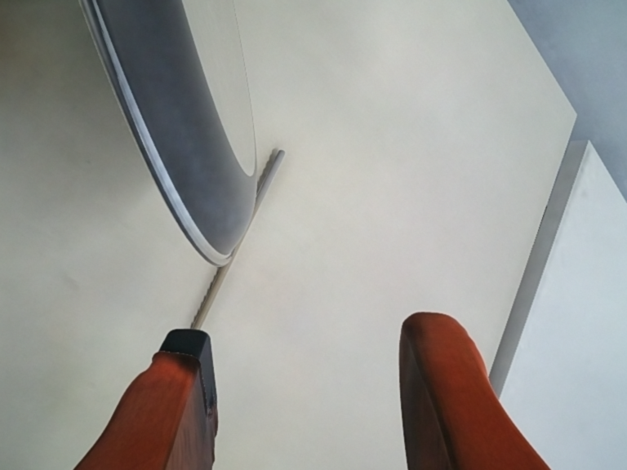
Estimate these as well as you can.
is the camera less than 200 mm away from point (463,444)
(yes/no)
yes
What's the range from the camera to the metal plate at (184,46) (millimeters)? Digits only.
171
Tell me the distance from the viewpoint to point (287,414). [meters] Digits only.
0.449
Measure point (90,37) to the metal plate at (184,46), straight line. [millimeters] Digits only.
208
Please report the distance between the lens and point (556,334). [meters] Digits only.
0.655
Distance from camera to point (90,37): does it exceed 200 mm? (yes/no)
yes
